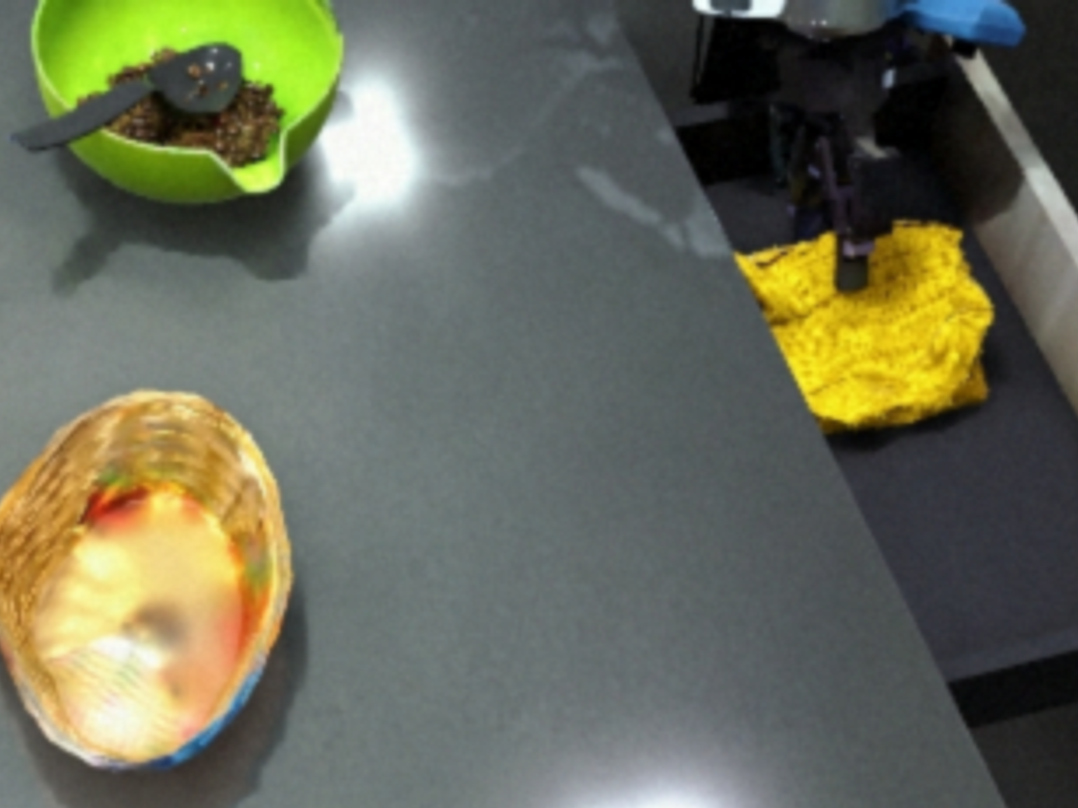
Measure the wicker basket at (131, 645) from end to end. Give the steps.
True size ≈ 17.1 cm
Opposite edges: (0, 654), (279, 514)
Apparent size = √((279 − 0)² + (654 − 514)²) = 312 px
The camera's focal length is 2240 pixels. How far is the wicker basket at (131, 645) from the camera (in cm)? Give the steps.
Depth = focal length × true size ÷ apparent size = 2240 × 17.1 ÷ 312 = 122.8 cm
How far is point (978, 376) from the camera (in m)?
1.512
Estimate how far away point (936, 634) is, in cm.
142.2
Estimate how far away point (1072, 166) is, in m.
2.709
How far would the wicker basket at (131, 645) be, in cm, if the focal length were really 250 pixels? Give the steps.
Depth = focal length × true size ÷ apparent size = 250 × 17.1 ÷ 312 = 13.7 cm
